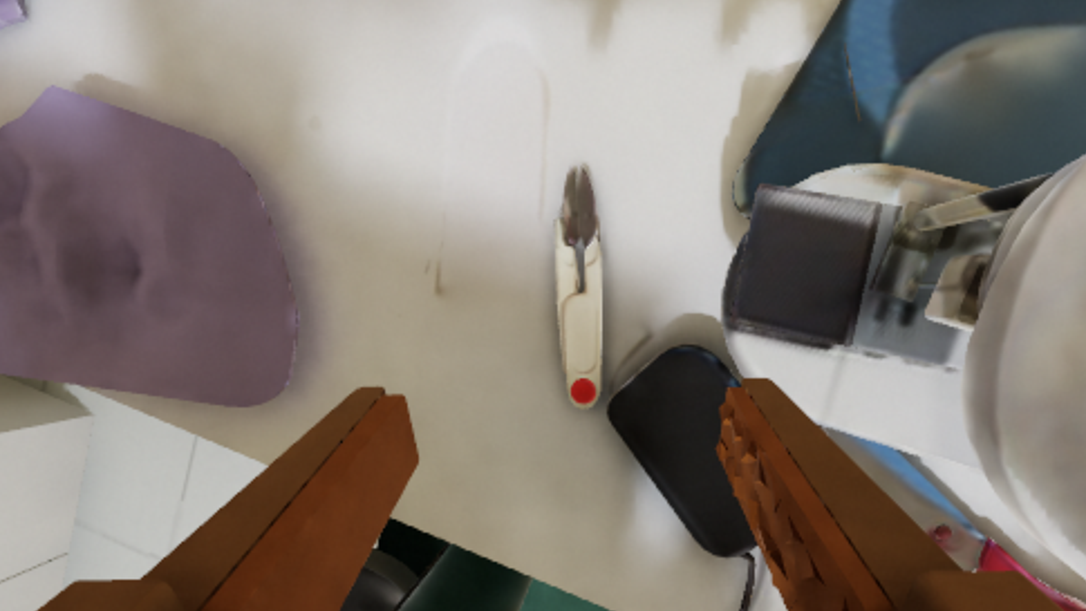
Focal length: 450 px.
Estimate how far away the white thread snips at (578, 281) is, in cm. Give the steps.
Actual span ~ 11.4 cm
Edges: (574, 172), (584, 409)
Apparent span = sqrt((584 - 574)**2 + (409 - 172)**2) = 237 px
Distance = focal length * actual span / apparent span = 450 * 11.4 / 237 = 21.6 cm
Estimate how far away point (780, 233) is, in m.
0.134
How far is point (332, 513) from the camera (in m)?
0.046
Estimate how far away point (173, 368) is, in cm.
23.7
